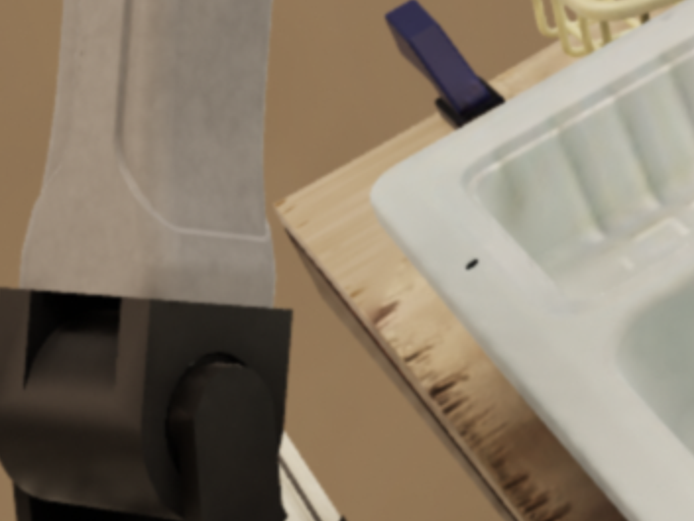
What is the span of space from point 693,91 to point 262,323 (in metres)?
0.261

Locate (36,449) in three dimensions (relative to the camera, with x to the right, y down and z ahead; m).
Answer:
(-0.094, 0.057, 0.707)

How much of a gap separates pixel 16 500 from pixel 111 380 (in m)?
0.073

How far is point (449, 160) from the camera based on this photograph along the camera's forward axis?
2.928 ft

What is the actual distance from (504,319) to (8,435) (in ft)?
0.588

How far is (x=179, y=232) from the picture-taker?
0.687 m

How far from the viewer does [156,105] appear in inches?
27.17

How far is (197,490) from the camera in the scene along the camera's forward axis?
0.684 m

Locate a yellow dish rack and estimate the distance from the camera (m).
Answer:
[586, 2], 0.954 m

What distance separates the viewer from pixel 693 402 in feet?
2.569

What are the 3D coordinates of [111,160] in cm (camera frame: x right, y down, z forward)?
(-7.0, -3.0, 69.4)

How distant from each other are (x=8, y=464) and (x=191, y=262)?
0.091 meters

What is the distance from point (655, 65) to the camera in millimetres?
893

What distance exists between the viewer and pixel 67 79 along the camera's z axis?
712mm

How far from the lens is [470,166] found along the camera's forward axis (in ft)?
2.902
